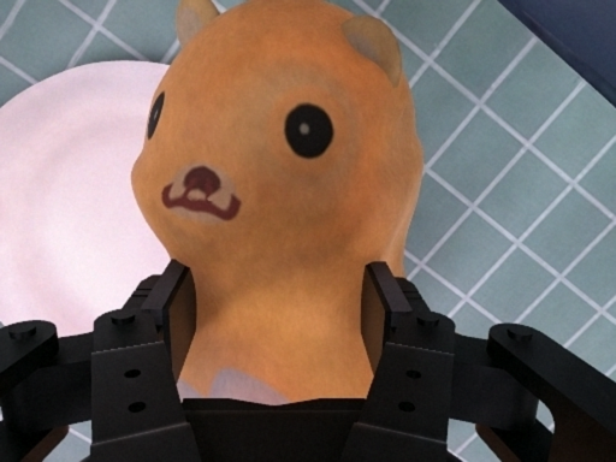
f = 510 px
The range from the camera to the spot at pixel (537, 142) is 298mm.
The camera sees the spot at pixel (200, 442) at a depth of 75mm.
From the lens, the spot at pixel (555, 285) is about 326mm away.
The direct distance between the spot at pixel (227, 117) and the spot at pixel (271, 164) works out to 16mm.
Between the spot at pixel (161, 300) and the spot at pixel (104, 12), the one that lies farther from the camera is the spot at pixel (104, 12).
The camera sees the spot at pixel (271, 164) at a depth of 124mm.
